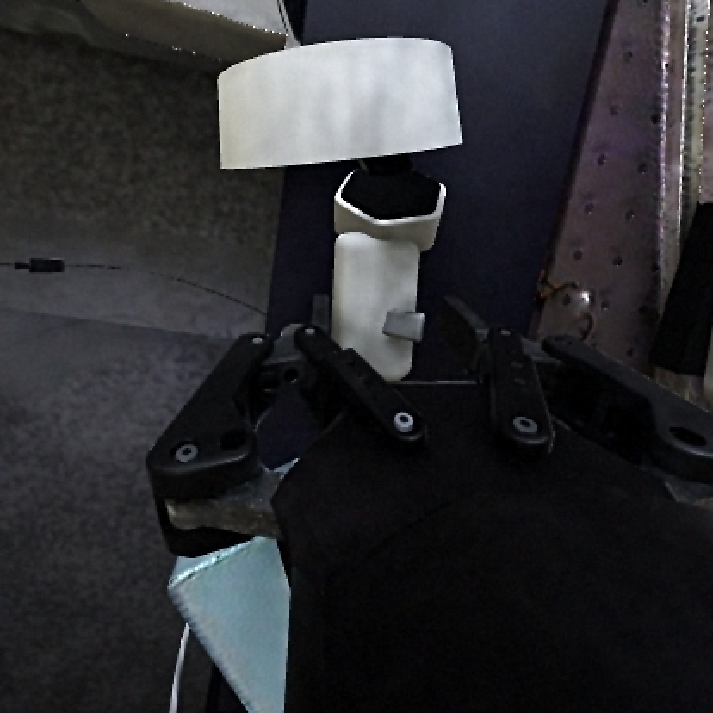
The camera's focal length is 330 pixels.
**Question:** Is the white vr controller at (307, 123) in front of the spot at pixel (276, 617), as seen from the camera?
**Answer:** yes

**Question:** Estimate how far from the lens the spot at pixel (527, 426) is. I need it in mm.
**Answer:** roughly 83 millimetres

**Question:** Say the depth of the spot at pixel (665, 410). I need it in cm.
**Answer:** roughly 9.9 centimetres

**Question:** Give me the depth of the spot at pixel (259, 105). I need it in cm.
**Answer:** roughly 7.6 centimetres

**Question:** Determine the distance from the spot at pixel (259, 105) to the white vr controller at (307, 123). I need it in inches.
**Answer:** roughly 0.6 inches

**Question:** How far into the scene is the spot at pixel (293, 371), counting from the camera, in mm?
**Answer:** roughly 119 millimetres

